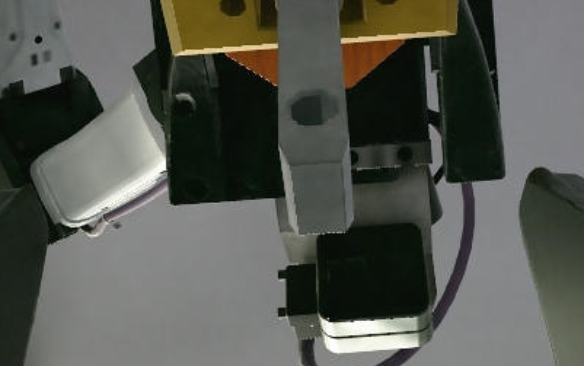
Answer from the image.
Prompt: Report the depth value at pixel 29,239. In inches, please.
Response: about 5.7 inches

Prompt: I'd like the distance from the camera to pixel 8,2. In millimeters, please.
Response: about 587 millimeters

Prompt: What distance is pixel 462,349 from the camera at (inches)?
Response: about 42.7 inches

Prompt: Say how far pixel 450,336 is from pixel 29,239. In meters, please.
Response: about 0.980 meters

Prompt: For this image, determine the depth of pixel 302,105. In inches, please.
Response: about 6.3 inches

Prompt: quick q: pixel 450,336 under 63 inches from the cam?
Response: yes

